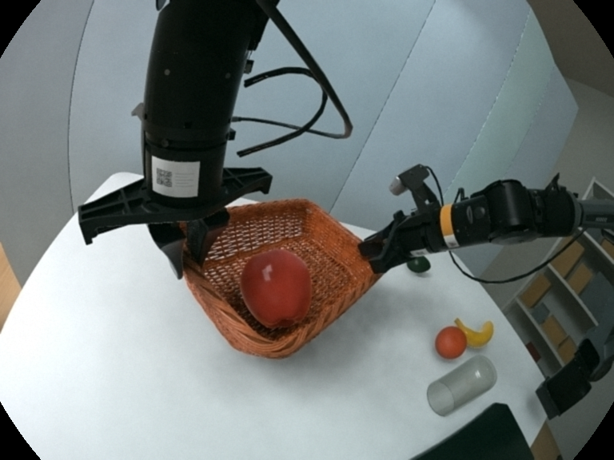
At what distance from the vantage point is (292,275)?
8.97 inches

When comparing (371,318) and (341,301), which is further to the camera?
(371,318)

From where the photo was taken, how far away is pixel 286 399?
0.23 metres

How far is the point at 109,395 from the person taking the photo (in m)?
0.14

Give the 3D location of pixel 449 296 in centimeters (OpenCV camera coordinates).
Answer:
(38.7, 18.1, 56.2)

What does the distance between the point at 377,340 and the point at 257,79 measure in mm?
380

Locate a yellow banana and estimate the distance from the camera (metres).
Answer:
[474,338], 0.396 metres

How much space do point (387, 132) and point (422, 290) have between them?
1.536 feet

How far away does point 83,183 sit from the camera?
1.376ft

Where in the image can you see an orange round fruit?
(448, 340)

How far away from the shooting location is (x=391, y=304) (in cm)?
44.2

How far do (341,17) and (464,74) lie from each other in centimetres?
45.0

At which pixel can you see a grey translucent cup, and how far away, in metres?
(474, 374), 0.228 metres

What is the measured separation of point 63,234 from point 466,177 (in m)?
1.18

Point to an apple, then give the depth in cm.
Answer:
[282, 288], 21.9 cm

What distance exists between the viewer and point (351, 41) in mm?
478

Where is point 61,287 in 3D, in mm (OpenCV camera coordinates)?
(-310, 73, 186)

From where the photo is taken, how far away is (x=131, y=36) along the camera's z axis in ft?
0.95

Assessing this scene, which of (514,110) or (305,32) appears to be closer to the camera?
(305,32)

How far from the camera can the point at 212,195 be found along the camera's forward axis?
0.512ft

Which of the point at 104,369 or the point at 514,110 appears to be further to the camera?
the point at 514,110
